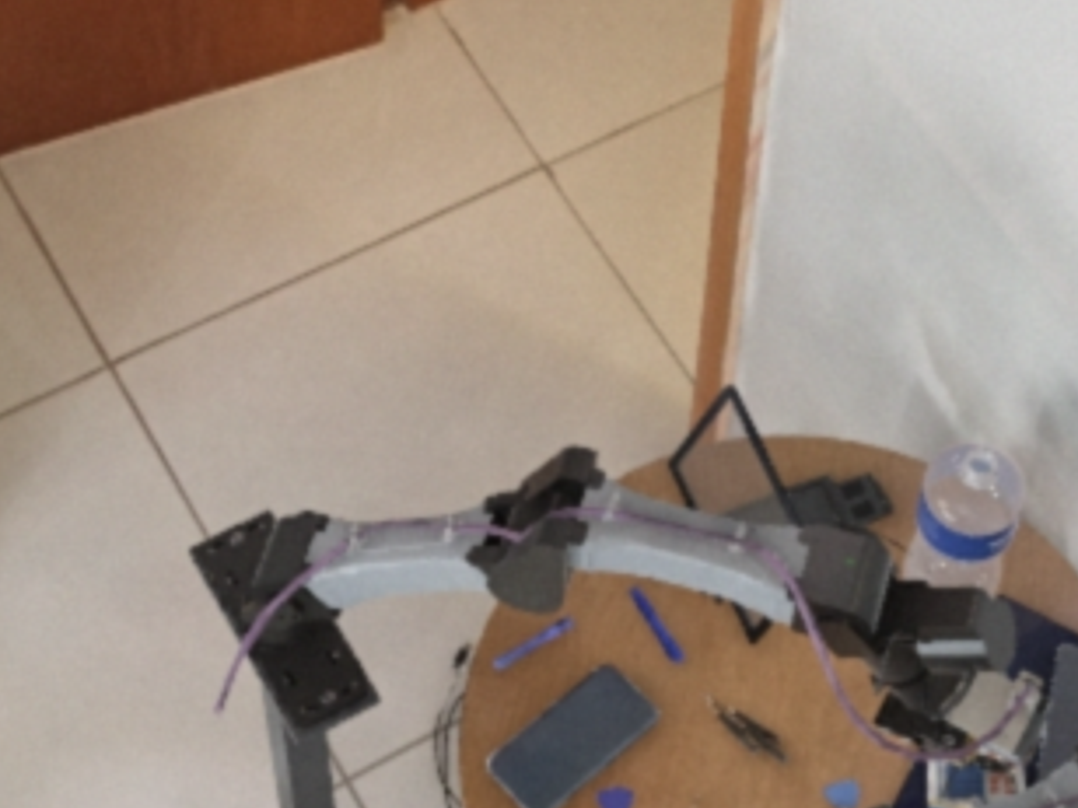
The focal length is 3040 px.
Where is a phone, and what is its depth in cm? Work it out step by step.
Pixel: (617, 704)
Endpoints: (510, 793), (636, 685)
Span in pixels = √((636 − 510)² + (793 − 685)²) = 166 px
Physical span ≈ 14.5 cm
Depth = focal length × physical span / span in pixels = 3040 × 14.5 / 166 = 265.5 cm
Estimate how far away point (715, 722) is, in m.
2.632
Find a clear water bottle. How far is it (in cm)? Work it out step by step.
Pixel: (953, 501)
Endpoints: (917, 503), (1014, 527)
Span in pixels = √((1014 − 917)² + (527 − 503)²) = 100 px
Physical span ≈ 8.4 cm
Depth = focal length × physical span / span in pixels = 3040 × 8.4 / 100 = 255.4 cm
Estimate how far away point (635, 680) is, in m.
2.650
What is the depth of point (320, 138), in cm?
389.2
